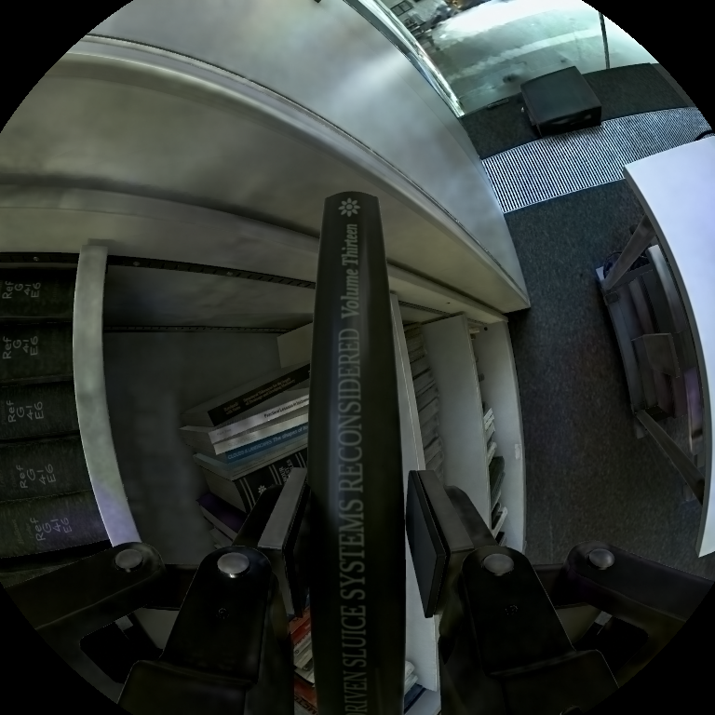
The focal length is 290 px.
Looking at the black book seen at (344, 312) and the black case seen at (574, 109), the camera sits closer to the black book.
From the look of it, the spot at (283, 317) is 50.1 centimetres from the camera.
When the spot at (267, 438) and the spot at (325, 84) are compared by camera distance, the farther is the spot at (267, 438).
In camera coordinates, the spot at (525, 597) has a depth of 2.6 centimetres.
The 3D distance between the black book seen at (344, 312) and the black case seen at (574, 109) comes to 138.3 centimetres.
From where the picture was taken, the spot at (325, 462) is about 6.6 centimetres away.
